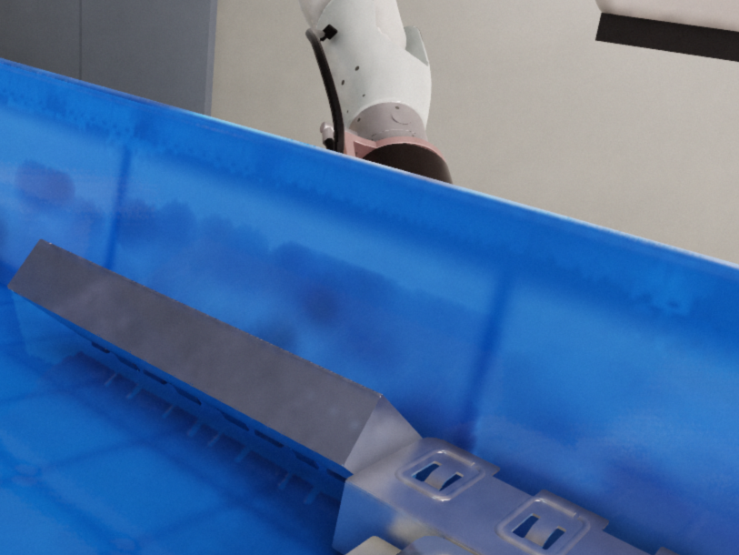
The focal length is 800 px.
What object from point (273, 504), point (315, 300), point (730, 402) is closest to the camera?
point (730, 402)

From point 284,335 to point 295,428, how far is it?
1.99 inches

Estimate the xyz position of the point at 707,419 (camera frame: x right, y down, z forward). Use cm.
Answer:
(6.3, 2.7, 15.4)

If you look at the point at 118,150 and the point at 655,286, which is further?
the point at 118,150

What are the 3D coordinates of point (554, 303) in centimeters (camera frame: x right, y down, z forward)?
(3.8, 0.5, 16.9)

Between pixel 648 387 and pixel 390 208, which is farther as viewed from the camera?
pixel 390 208

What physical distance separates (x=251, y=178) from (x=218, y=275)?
2.9 cm

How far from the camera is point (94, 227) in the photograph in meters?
0.25

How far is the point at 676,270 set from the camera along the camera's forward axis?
0.511ft

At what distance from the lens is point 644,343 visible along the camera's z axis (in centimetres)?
16.0

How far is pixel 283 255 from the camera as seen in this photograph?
208 mm

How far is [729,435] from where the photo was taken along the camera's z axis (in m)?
0.15

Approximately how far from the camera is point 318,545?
0.17m

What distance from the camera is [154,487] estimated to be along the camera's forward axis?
0.17 m

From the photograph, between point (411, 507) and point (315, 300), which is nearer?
point (411, 507)

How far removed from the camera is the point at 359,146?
547 millimetres

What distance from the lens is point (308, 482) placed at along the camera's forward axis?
0.621ft

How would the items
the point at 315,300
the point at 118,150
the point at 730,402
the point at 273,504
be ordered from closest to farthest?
the point at 730,402
the point at 273,504
the point at 315,300
the point at 118,150

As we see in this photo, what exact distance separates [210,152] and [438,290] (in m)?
0.08

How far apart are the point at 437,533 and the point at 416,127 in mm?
462

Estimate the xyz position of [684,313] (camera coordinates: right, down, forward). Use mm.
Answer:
(59, 7, 155)

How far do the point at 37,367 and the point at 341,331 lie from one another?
86 mm
